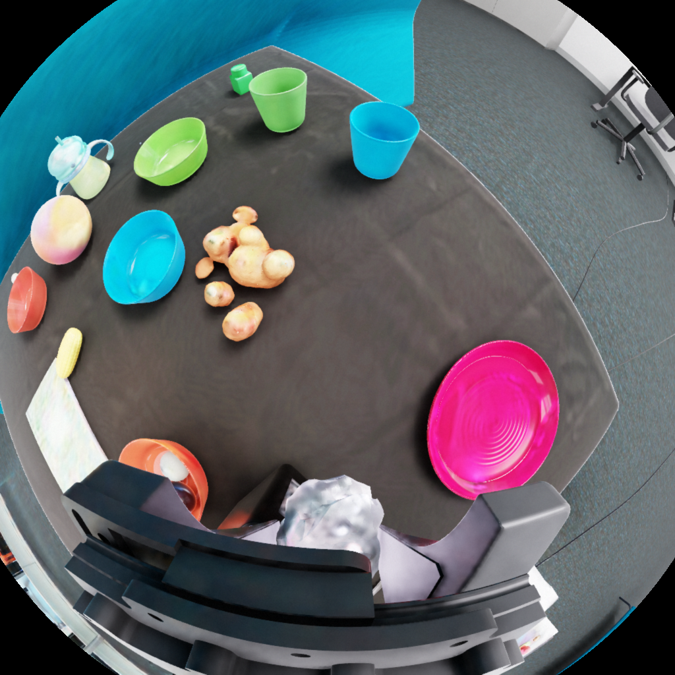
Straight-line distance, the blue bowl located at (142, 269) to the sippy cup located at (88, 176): 0.234 m.
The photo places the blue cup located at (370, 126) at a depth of 0.272 m.
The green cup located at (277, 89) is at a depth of 0.279 m.
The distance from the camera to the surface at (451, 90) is 1.007 m.
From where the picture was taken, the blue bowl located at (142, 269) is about 0.294 m away.
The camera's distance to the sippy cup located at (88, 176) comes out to 0.269 m.
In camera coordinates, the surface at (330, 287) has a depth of 0.296 m.
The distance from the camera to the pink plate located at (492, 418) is 0.279 m.
